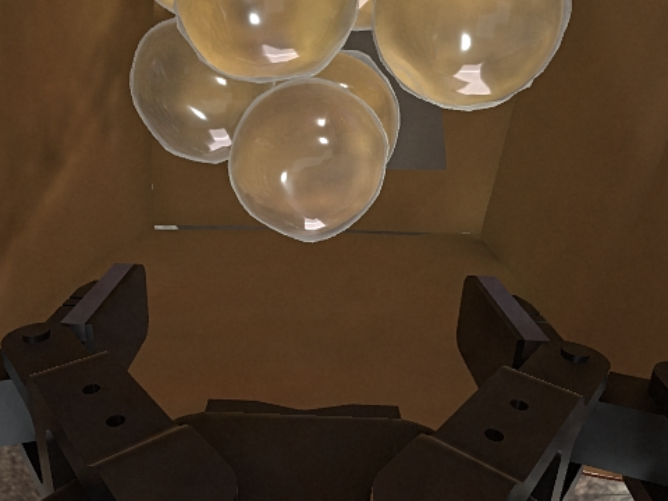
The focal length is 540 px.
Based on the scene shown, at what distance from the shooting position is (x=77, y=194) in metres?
0.286

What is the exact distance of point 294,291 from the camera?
30.8 centimetres

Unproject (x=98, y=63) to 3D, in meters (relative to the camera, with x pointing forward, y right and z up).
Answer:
(0.286, -0.129, 0.103)

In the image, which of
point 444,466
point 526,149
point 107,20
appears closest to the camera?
point 444,466

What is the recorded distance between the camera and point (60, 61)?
0.246 meters

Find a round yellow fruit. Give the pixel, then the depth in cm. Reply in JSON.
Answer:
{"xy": [276, 160], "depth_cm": 23.6}

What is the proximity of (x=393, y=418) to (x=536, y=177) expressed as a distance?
28.8 centimetres

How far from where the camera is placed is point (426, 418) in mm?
210

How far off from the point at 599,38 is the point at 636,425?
0.253 metres

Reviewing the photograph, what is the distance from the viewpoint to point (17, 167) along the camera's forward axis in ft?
0.739

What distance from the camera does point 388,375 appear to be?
0.772ft

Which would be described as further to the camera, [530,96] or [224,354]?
[530,96]

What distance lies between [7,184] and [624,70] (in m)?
0.284

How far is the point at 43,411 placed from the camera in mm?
75

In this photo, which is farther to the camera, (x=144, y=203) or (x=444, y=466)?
(x=144, y=203)

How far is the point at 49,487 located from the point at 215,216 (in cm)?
33.7

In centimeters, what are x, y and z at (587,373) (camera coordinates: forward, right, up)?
(9.8, 4.5, -2.2)

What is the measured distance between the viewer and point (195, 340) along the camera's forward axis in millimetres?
251
